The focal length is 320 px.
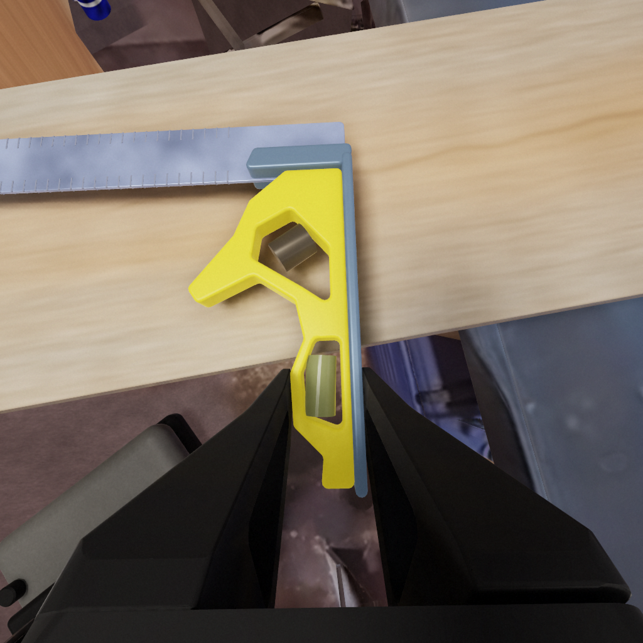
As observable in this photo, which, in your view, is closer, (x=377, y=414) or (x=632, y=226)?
(x=377, y=414)

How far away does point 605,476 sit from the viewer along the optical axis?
6.04 inches

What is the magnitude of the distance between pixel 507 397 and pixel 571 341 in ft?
0.138

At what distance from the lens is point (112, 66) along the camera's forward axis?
0.907 m

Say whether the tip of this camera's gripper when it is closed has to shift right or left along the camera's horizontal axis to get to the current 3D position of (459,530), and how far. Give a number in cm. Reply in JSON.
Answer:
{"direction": "right", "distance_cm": 1.7}

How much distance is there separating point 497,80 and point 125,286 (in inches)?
7.89

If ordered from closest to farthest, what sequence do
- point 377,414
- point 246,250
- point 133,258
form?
point 377,414
point 246,250
point 133,258

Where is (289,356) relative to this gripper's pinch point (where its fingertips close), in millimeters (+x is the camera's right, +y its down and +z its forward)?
(-15, -7, 19)

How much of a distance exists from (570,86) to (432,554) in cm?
21.0

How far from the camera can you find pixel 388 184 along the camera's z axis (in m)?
0.147

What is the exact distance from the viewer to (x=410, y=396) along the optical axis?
0.682 metres

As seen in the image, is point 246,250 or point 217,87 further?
point 217,87

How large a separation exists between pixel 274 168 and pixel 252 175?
0.010 metres

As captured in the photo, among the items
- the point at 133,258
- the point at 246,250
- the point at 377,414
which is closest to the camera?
the point at 377,414

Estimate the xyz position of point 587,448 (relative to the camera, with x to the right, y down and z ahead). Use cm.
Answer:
(13.0, 6.2, 15.5)

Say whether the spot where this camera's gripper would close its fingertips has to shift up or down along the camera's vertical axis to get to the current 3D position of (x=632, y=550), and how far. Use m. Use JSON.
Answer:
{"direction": "down", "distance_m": 0.085}

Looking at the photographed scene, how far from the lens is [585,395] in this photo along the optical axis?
0.159 m

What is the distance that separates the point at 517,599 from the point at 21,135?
0.237 metres

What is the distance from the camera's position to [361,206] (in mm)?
146

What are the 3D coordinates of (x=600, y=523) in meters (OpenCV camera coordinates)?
(0.131, 0.095, 0.150)

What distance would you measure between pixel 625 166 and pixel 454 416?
0.638m

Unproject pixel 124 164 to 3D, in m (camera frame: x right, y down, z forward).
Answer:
(-0.082, -0.065, 0.132)

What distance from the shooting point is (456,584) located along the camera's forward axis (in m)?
0.042

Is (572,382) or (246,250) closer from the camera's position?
(246,250)

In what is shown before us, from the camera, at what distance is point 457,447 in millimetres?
62

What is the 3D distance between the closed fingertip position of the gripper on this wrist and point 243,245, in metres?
0.059

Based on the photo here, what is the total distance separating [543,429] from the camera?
0.157m
